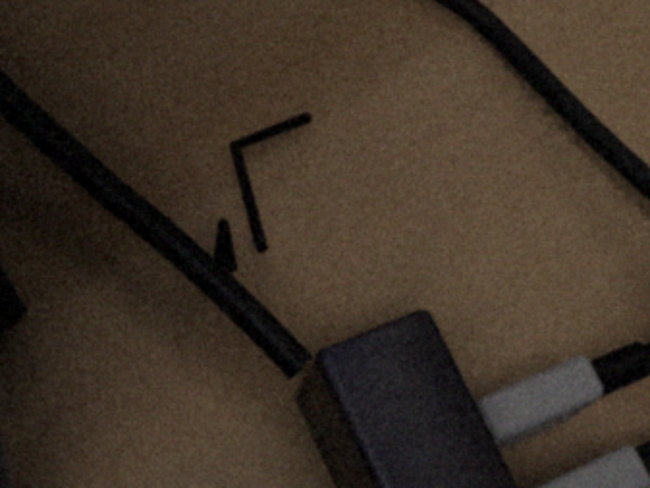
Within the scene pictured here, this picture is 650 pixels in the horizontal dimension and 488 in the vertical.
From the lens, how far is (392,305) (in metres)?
0.194

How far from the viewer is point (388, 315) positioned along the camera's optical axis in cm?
19.4

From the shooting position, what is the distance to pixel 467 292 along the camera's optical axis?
0.648 feet

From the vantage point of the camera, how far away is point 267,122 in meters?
0.203

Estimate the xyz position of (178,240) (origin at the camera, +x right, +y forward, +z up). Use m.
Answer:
(-0.020, 0.181, 0.001)

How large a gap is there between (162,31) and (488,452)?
87mm

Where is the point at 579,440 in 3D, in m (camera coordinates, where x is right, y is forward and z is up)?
(0.039, 0.191, -0.030)

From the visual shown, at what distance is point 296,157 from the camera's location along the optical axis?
0.660 ft

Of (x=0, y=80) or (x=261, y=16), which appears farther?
(x=261, y=16)

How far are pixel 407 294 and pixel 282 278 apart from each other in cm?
1.9

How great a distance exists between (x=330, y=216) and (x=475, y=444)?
0.048 meters

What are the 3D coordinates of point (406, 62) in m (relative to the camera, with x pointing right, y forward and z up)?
(0.013, 0.211, 0.030)

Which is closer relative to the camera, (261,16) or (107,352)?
(107,352)

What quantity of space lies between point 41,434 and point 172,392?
1.9cm

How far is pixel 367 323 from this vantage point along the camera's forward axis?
193 mm

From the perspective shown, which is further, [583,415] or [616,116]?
[616,116]

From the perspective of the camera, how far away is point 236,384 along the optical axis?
0.185 meters

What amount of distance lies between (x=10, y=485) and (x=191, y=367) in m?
0.066

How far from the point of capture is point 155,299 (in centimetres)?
18.8

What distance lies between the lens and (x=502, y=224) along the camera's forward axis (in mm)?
203

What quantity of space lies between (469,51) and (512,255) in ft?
0.122
